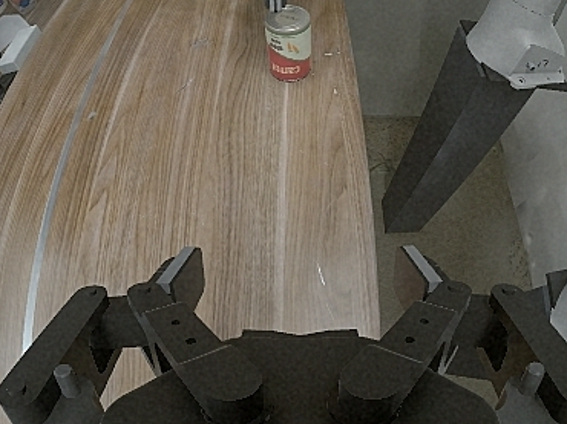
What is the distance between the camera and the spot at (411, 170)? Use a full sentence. The z-distance from the camera to the spot at (411, 170) is 94.4 centimeters.
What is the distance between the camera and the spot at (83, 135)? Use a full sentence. The z-distance from the camera to the spot at (83, 135) is 49.1 centimeters.
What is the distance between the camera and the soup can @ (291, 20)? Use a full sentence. The z-distance from the camera to the soup can @ (291, 20) is 41.6 centimeters.
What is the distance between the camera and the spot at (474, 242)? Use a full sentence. The z-distance from the camera to the spot at (474, 242) is 125.8 centimeters.
